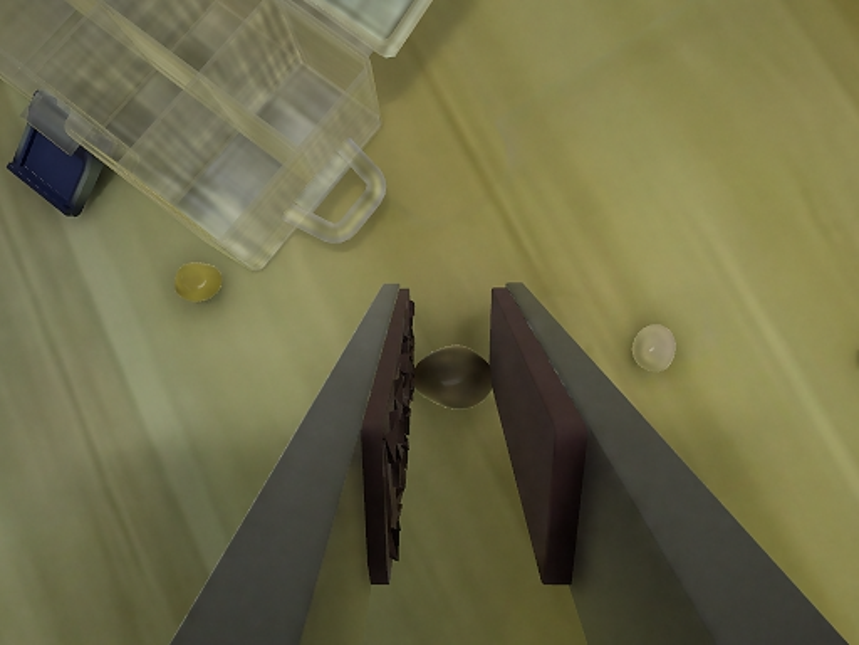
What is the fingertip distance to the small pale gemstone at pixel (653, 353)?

The gap from the gripper tips to the small pale gemstone at pixel (653, 353) is around 6.7 centimetres.

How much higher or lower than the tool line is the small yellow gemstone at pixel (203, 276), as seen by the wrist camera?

In the gripper's frame, the small yellow gemstone at pixel (203, 276) sits relative to its pointing line, up or down, at 0.2 centimetres up.

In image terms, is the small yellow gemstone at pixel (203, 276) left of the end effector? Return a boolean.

true

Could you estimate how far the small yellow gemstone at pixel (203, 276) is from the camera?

The distance from the camera to the small yellow gemstone at pixel (203, 276) is 13.8 centimetres.

